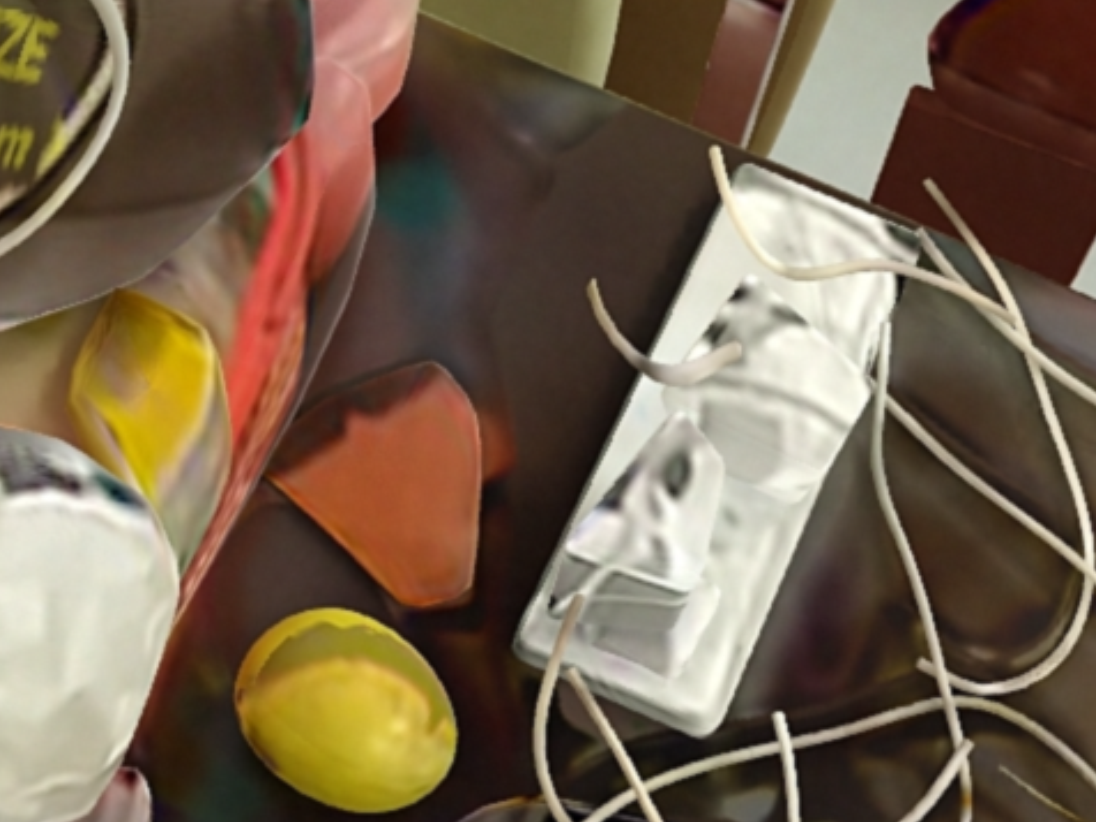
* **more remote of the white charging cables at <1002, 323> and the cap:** the white charging cables
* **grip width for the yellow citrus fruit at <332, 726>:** 8.0 centimetres
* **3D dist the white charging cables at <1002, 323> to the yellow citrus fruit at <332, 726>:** 32.4 centimetres
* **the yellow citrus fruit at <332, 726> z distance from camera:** 68.8 centimetres
